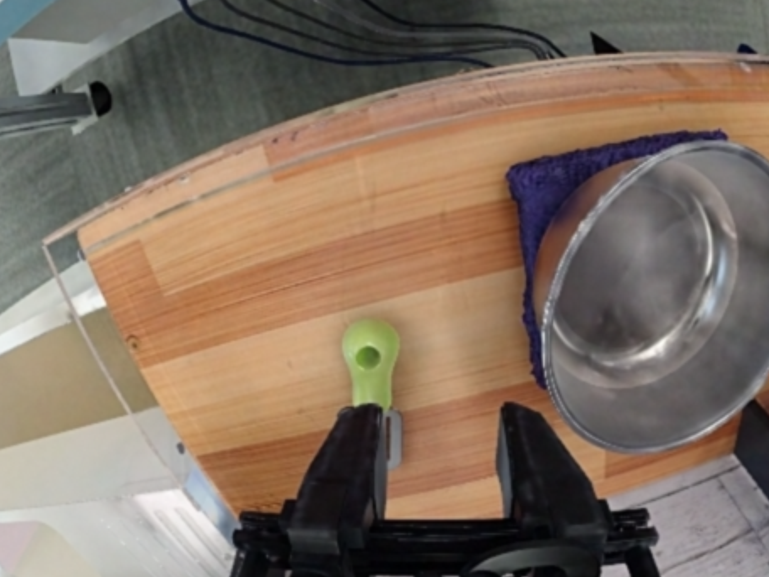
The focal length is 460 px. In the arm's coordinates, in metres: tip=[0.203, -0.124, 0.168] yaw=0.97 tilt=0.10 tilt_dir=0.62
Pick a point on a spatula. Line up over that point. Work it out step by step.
Spatula: at (371, 368)
Where the gripper would land: (425, 322)
Error right in the image ≈ -0.024 m
Error up in the image ≈ -0.009 m
Image right, in the arm's axes = (cos(yaw), sin(yaw)) = (cos(0.97), sin(0.97)) = (0.565, 0.825)
Image up, in the arm's axes = (-sin(yaw), cos(yaw)) = (-0.825, 0.565)
Move = error right × image right + error up × image up = -0.024 × (0.565, 0.825) + (-0.009) × (-0.825, 0.565) = (-0.006, -0.025) m
New position = tip + move = (0.203, -0.124) + (-0.006, -0.025) = (0.197, -0.149) m
Length of the move = √((-0.006)² + (-0.025)²) = 0.026 m
Lined up to begin with (within 0.02 m)? 0.026 ≥ 0.02, so no
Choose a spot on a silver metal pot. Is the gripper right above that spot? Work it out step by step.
Silver metal pot: at (683, 291)
Where the gripper would land: (425, 322)
Error right in the image ≈ 0.117 m
Error up in the image ≈ 0.020 m
Image right, in the arm's axes = (cos(yaw), sin(yaw)) = (cos(0.97), sin(0.97)) = (0.565, 0.825)
Image up, in the arm's axes = (-sin(yaw), cos(yaw)) = (-0.825, 0.565)
Move = error right × image right + error up × image up = 0.117 × (0.565, 0.825) + 0.020 × (-0.825, 0.565) = (0.050, 0.108) m
New position = tip + move = (0.203, -0.124) + (0.050, 0.108) = (0.253, -0.016) m
Length of the move = √(0.050² + 0.108²) = 0.119 m
Lined up (within 0.02 m)? 0.119 ≥ 0.02, so no
